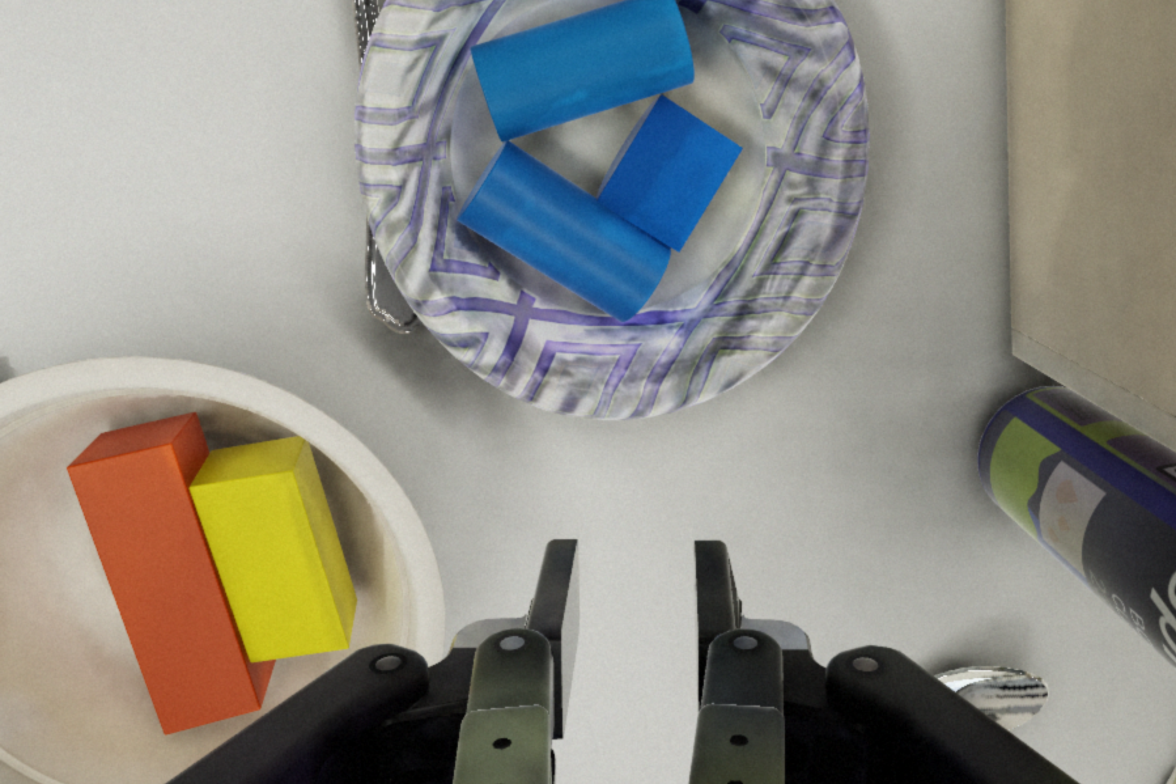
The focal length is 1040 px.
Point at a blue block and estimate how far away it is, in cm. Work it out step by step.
Position in the image: (670, 206)
Edges: (634, 224), (699, 119)
Apparent size = √((699 - 634)² + (224 - 119)²) = 123 px
True size ≈ 3.7 cm
Depth = focal length × true size / apparent size = 1040 × 3.7 / 123 = 31.3 cm
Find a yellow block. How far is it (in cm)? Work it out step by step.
Position in the image: (297, 604)
Edges: (242, 445), (307, 654)
Apparent size = √((307 - 242)² + (654 - 445)²) = 219 px
True size ≈ 6.7 cm
Depth = focal length × true size / apparent size = 1040 × 6.7 / 219 = 31.8 cm
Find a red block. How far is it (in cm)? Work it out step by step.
Position in the image: (161, 605)
Edges: (127, 426), (220, 719)
Apparent size = √((220 - 127)² + (719 - 426)²) = 307 px
True size ≈ 9.3 cm
Depth = focal length × true size / apparent size = 1040 × 9.3 / 307 = 31.5 cm
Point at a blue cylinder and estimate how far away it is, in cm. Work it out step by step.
Position in the image: (589, 53)
Edges: (484, 95), (686, 32)
Apparent size = √((686 - 484)² + (95 - 32)²) = 212 px
True size ≈ 5.9 cm
Depth = focal length × true size / apparent size = 1040 × 5.9 / 212 = 28.9 cm
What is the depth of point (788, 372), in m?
0.359
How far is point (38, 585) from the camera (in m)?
0.329
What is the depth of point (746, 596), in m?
0.379
